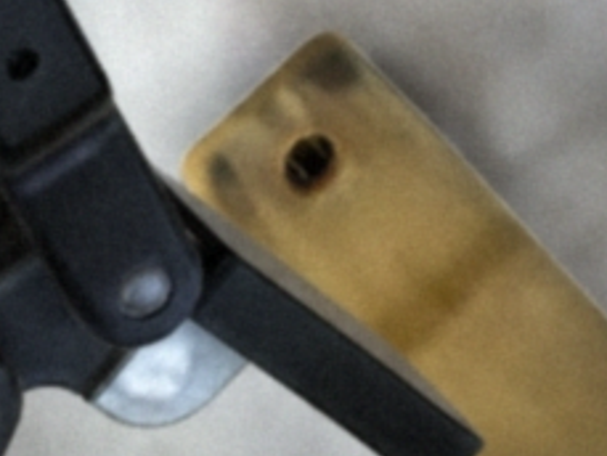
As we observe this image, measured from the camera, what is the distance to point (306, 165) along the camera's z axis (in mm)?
740

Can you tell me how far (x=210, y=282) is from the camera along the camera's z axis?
56.7 centimetres

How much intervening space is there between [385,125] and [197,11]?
3.6 cm

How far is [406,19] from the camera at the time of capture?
75.7 cm

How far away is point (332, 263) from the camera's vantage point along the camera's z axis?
724 mm

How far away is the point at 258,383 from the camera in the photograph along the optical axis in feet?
2.45

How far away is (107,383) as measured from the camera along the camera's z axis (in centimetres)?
56.9

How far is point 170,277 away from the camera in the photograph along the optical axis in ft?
1.84

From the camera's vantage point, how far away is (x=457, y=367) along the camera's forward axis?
0.71 m

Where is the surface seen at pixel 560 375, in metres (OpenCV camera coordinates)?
(0.028, 0.016, 0.698)

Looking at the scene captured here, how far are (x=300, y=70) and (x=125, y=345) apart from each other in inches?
7.30

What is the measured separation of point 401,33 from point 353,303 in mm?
49

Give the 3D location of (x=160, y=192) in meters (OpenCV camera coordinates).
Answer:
(-0.012, -0.003, 0.557)

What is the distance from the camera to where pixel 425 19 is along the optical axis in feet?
2.48

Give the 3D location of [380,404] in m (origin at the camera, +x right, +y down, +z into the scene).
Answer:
(0.007, 0.016, 0.581)
